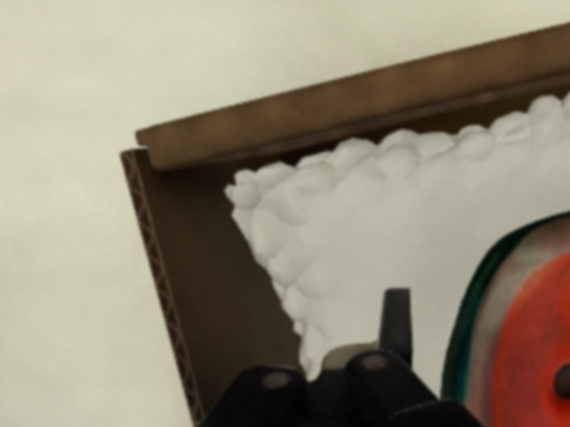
Measured from the camera, the spot at (51, 374) is 26.5 cm away.
As the crow flies, the spot at (554, 34) to the spot at (41, 279) is 21.9 cm.
Measured point to point, the spot at (297, 362) and the spot at (320, 26) are 11.6 cm apart.
The spot at (554, 34) is at a depth of 9.8 cm.
The spot at (320, 26) sits 22.1 cm from the camera.
